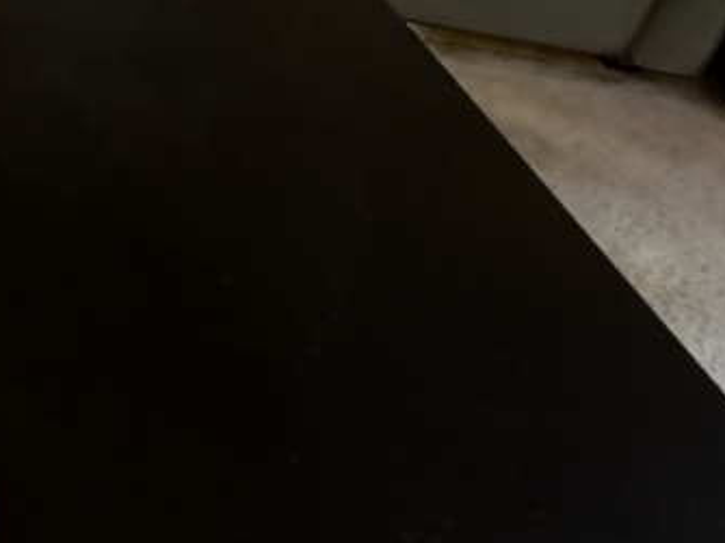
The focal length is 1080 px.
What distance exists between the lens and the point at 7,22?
0.30 m

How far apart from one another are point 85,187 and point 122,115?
0.04 metres

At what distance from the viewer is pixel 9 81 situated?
267mm

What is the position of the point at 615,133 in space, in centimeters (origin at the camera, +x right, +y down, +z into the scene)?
(37.4, -20.2, 167.0)

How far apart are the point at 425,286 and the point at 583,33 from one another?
5.276ft

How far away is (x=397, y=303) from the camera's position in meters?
0.24

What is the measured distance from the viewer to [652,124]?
1761 mm

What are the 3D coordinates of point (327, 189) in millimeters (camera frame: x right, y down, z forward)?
(-9, -20, 274)

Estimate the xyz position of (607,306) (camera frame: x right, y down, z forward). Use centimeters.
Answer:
(5.9, 0.9, 26.9)

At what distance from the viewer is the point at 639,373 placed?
0.806ft

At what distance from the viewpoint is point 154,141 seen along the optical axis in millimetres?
265

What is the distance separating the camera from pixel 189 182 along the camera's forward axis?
0.25m

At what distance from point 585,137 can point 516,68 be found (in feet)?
0.75

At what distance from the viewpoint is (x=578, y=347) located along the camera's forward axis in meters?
0.25

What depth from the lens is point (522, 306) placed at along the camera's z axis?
0.836ft
